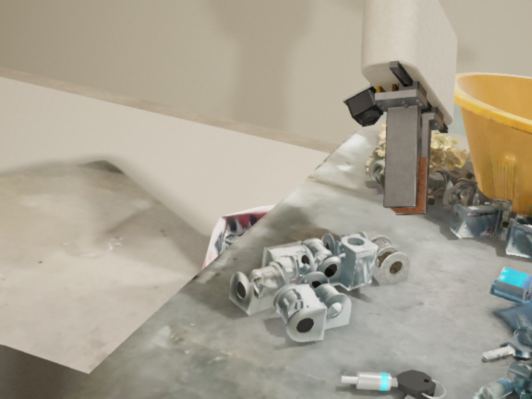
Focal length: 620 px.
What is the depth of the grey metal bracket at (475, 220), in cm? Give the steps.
True size ≈ 5.1 cm
Edges: (449, 221), (496, 220)
Size in pixels = √((496 - 449)² + (221 - 220)²) = 47 px
Distance = focal length × true size / size in pixels = 620 × 5.1 / 47 = 67.3 cm
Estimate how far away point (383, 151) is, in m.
0.852
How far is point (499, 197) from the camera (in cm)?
77.6
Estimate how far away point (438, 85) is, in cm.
52.4
